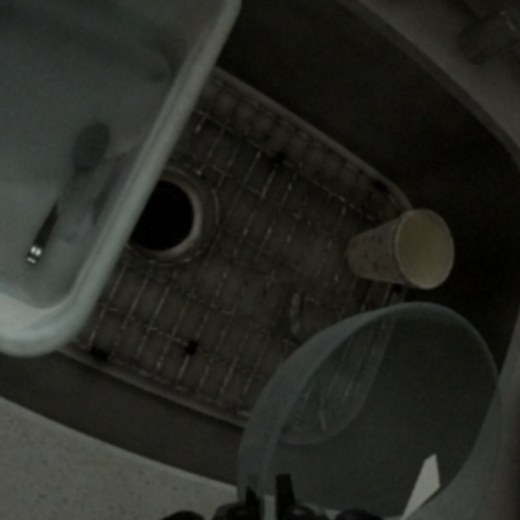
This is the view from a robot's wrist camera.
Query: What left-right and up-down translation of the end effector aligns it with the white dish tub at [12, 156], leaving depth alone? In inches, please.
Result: Roughly 9.2 inches left and 8.5 inches up.
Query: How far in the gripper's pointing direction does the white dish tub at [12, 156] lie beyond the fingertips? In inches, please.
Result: Approximately 5.9 inches.
